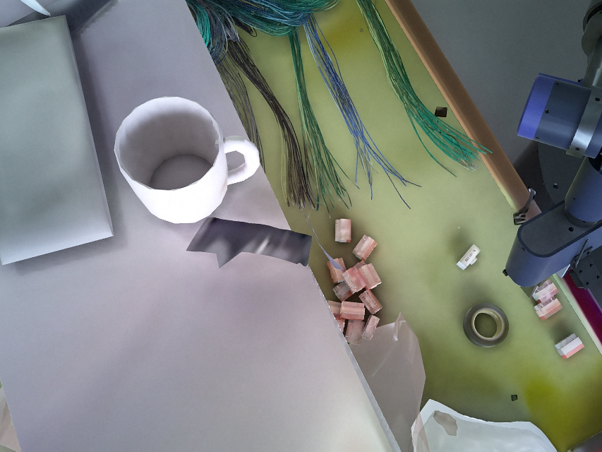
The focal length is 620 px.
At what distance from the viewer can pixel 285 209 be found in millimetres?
888

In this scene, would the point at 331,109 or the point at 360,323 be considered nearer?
the point at 360,323

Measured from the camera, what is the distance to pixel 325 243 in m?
0.87

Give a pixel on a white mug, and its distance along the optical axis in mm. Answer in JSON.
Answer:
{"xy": [181, 157], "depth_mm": 513}

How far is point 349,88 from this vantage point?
0.95 m

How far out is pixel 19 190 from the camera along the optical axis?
0.48 m

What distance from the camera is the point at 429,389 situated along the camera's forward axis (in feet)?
2.67

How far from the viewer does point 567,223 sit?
678 millimetres

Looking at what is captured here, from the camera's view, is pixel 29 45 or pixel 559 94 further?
pixel 559 94

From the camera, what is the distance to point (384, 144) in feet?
3.03

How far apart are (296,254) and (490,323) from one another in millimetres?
454

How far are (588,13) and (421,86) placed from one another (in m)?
0.35

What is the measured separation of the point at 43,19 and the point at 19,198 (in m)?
0.17

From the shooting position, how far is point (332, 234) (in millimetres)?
878

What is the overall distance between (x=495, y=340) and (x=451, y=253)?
13.5 cm

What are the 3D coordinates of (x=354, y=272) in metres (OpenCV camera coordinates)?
(0.073, 0.063, 0.835)

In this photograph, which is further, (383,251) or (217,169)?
(383,251)

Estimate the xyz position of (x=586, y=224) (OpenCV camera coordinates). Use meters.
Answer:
(0.313, -0.001, 0.668)
